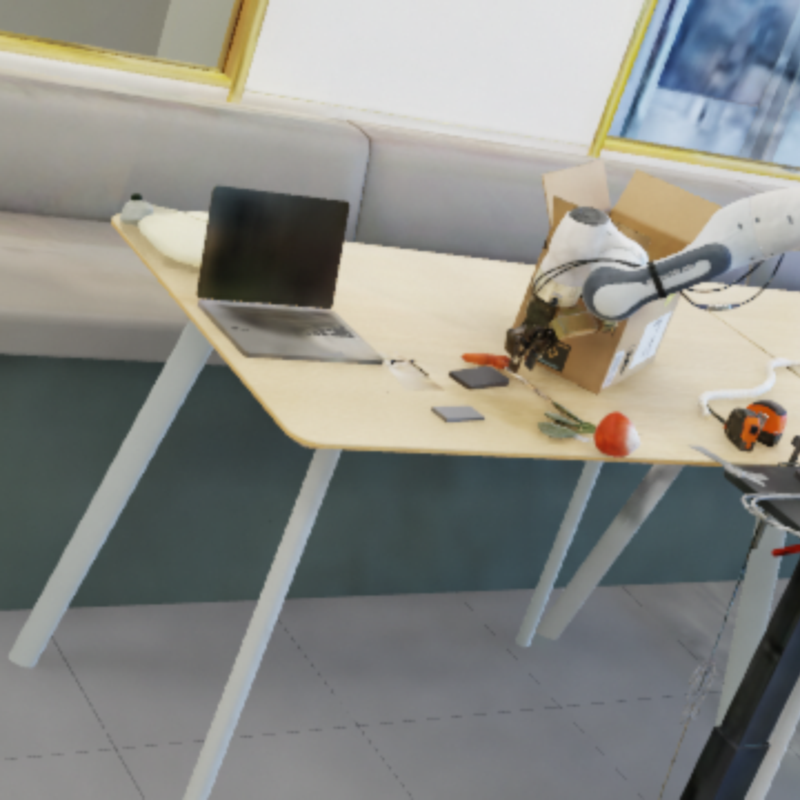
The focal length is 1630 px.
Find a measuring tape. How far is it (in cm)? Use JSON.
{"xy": [745, 434], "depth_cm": 308.5}
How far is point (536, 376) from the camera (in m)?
3.120
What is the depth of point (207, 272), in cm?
290.6
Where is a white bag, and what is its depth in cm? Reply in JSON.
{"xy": [187, 238], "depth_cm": 306.7}
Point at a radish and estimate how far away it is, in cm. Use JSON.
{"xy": [621, 430], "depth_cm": 283.1}
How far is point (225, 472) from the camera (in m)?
3.858
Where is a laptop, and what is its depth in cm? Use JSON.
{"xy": [303, 261], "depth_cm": 300.9}
